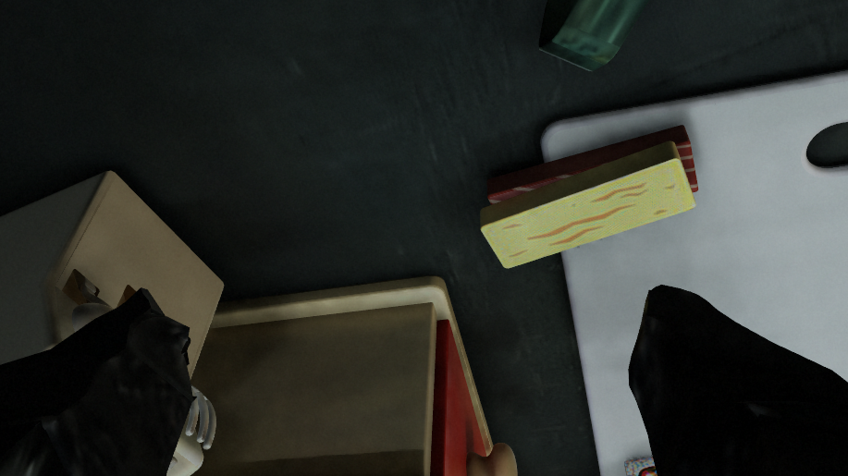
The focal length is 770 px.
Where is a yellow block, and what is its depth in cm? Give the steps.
Position in the image: (569, 220)
Edge pixels: (489, 243), (686, 172)
Apparent size = sqrt((686 - 489)^2 + (243 - 172)^2) = 209 px
Real size ≈ 7.5 cm
Distance = focal length * real size / apparent size = 770 * 7.5 / 209 = 27.6 cm
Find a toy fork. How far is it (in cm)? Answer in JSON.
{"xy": [201, 402], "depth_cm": 27.5}
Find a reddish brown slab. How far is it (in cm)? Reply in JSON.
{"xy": [546, 176], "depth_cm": 28.5}
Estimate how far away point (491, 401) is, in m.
0.409
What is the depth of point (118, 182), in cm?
30.1
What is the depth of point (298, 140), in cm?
29.6
